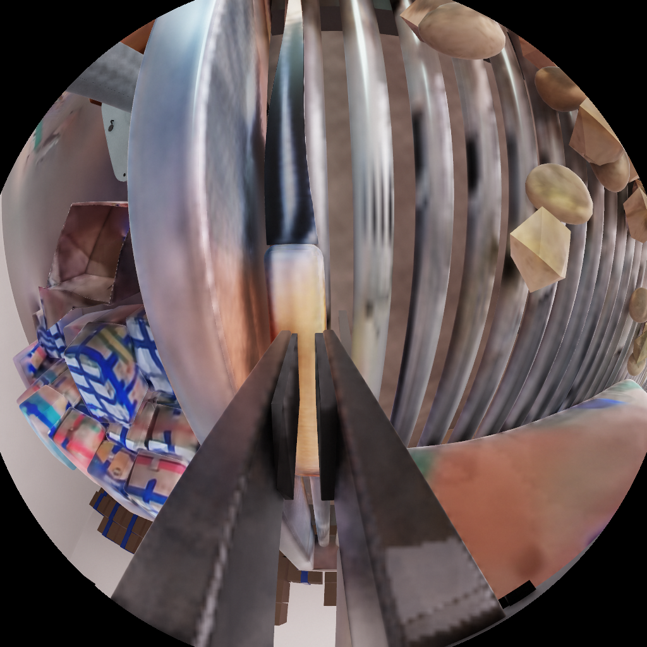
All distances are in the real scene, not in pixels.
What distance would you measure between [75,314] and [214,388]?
191.1 cm

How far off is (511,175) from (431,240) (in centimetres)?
7.4

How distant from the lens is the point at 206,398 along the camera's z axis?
0.253ft

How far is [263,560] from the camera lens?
0.068 ft

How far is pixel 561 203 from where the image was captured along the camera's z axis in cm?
6.7

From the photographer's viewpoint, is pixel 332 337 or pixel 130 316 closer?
pixel 332 337

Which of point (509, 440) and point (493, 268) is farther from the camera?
point (509, 440)

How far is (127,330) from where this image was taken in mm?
831

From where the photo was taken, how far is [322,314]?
103mm

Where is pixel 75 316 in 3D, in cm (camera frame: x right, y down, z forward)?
(-170.5, -4.6, 101.5)

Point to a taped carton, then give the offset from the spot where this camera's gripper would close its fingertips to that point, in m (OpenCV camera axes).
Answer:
[93,366], offset (-0.926, 0.156, 0.553)

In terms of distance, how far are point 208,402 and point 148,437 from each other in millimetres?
1243

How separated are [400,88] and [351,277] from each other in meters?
0.897

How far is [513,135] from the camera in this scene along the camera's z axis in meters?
0.075

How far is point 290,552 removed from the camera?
18.6 centimetres

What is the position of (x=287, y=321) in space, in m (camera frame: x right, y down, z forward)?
(-0.015, -0.001, 0.102)

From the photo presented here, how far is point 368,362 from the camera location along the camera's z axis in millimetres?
129
